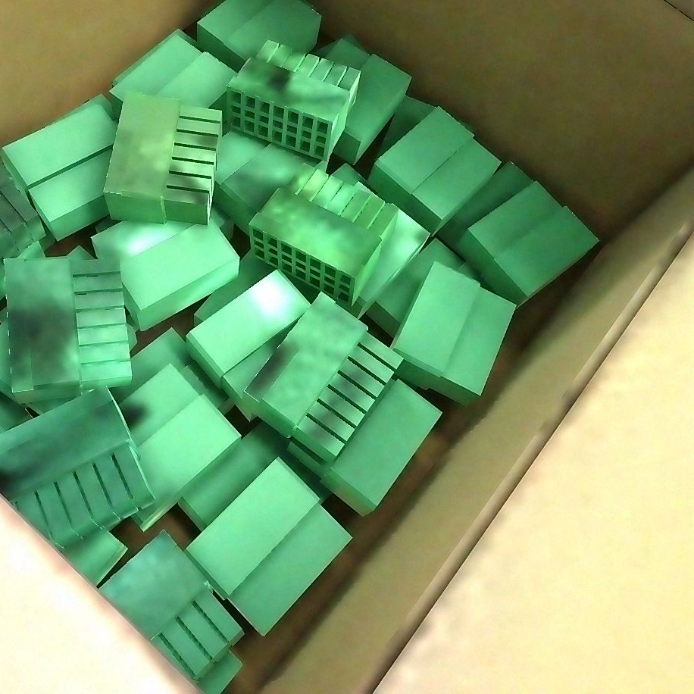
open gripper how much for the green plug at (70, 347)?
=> About 2.1 cm
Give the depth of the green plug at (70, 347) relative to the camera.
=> About 13.3 cm
